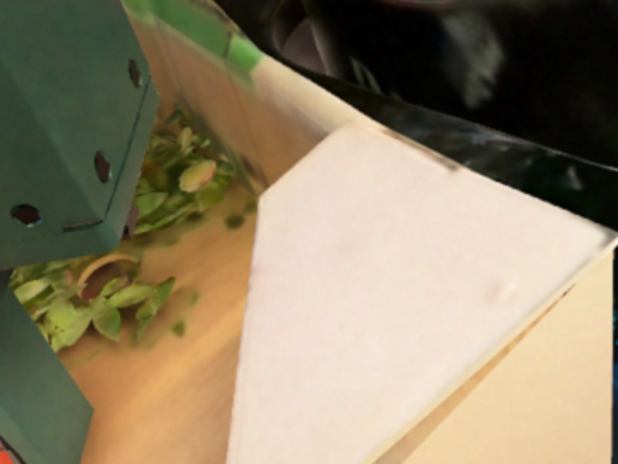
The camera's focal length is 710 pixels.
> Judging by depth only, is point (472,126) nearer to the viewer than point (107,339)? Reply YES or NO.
NO
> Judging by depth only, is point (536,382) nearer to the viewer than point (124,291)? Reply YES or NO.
YES
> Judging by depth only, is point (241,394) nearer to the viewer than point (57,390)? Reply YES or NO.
YES
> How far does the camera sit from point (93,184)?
about 10.7 cm
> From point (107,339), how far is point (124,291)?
about 1.6 cm
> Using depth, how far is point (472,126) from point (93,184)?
about 20.4 cm
